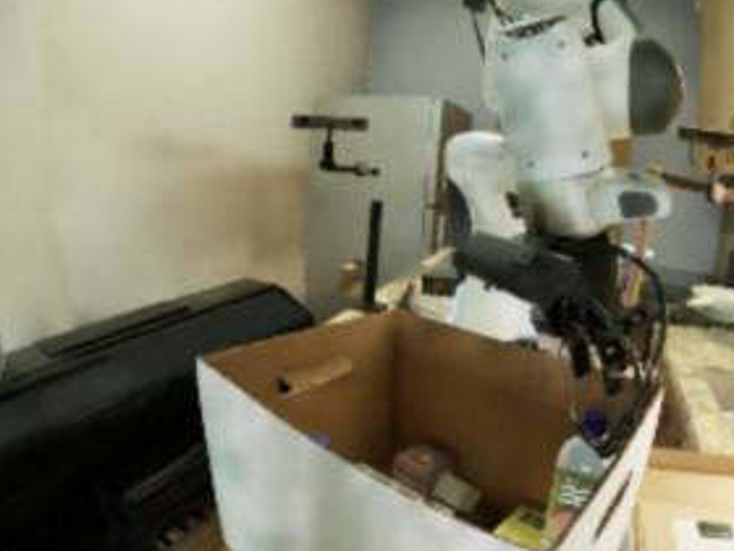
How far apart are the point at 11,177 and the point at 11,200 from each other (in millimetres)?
69

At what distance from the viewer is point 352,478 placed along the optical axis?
0.315 meters

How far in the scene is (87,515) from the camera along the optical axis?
1.326 meters

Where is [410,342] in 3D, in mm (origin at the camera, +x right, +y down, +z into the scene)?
(61, 95, 680)

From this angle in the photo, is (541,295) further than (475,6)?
No

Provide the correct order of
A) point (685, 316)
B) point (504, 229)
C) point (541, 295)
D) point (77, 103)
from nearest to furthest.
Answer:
point (541, 295)
point (504, 229)
point (77, 103)
point (685, 316)

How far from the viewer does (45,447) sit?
2.992ft

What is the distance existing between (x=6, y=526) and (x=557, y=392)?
1574mm

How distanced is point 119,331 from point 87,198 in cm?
49.4

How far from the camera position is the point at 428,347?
0.657 metres

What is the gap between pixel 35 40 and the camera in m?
1.116

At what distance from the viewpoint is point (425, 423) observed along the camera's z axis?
0.678m

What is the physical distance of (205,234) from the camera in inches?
79.73

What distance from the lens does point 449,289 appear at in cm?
126.1

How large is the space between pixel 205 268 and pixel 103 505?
3.622ft

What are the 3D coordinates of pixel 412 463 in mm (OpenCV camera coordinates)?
(57, 259, 628)

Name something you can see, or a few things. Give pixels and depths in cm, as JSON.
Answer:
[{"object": "black furniture", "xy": [135, 486], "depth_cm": 113.7}]

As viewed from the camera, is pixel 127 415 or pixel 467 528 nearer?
pixel 467 528
